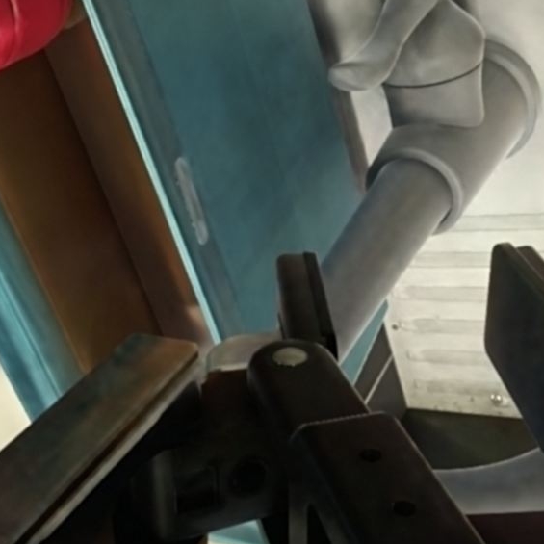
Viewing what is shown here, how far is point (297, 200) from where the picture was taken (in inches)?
12.06

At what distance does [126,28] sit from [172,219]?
48 millimetres

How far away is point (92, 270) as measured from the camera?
330 mm

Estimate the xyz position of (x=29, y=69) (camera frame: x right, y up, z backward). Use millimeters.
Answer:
(-80, 67, -302)

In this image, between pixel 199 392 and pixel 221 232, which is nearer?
pixel 199 392

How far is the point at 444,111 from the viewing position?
1.014ft

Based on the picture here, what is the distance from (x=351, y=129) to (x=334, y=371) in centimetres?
28.9

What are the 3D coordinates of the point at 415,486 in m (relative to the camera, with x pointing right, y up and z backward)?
(0.014, -0.021, -0.090)

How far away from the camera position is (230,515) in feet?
0.401

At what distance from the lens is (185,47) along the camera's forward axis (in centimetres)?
25.0

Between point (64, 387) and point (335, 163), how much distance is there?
0.414ft

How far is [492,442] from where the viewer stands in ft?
1.430

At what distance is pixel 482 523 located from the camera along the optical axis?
0.313ft

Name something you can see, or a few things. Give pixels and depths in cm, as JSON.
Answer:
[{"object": "sink faucet", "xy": [427, 198], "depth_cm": 29.3}, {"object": "tap lever", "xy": [424, 38], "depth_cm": 29.8}]

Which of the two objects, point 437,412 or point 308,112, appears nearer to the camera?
point 308,112

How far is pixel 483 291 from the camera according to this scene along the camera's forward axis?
0.416 m

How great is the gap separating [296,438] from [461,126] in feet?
0.758

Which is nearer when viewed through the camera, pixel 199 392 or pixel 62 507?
pixel 62 507
